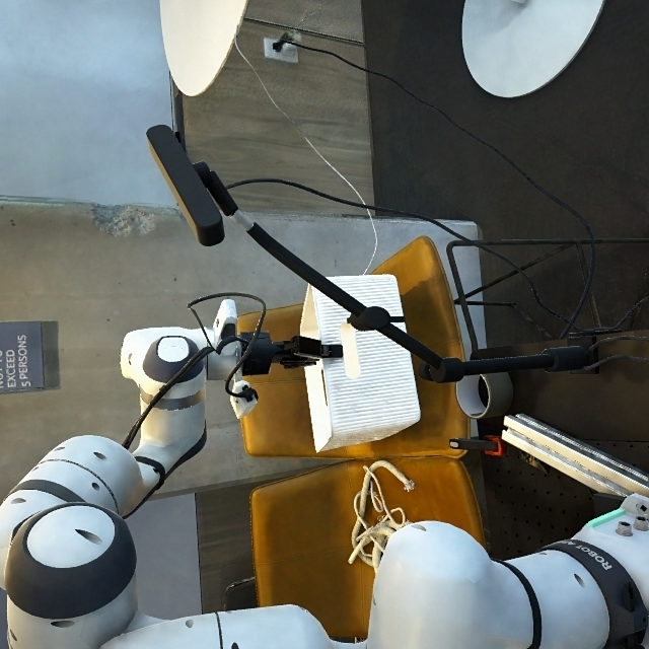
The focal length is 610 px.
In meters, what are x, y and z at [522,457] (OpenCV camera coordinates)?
(0.316, 0.212, 0.964)

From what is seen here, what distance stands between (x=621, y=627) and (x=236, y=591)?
1695mm

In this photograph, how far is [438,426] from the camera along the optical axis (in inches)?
47.67

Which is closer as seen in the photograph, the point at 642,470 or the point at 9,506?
the point at 9,506

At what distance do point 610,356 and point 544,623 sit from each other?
39.6 cm

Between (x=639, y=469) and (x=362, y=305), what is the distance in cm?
42.1

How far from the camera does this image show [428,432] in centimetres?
123.7

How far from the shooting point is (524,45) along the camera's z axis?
6.198ft

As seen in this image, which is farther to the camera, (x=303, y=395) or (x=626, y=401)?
(x=303, y=395)

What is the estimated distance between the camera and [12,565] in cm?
49.0

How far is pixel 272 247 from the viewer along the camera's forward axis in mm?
724

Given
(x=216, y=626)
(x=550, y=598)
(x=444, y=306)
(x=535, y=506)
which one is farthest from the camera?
(x=444, y=306)

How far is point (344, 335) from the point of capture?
1.435 m

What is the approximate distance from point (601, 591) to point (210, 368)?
611 millimetres

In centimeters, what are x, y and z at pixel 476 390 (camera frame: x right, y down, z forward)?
(26.5, 11.6, 106.0)

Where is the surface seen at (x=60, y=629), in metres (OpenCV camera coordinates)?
(-0.214, 0.247, 0.491)

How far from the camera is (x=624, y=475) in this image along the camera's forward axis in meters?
0.764

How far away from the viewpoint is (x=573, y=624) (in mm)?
593

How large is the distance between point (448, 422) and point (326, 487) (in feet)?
1.449

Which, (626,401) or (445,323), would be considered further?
(445,323)

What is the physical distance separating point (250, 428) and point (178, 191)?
0.896 metres

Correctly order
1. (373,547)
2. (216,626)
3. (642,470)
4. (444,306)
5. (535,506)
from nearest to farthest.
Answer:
(216,626), (642,470), (535,506), (444,306), (373,547)

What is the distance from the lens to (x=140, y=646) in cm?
49.0
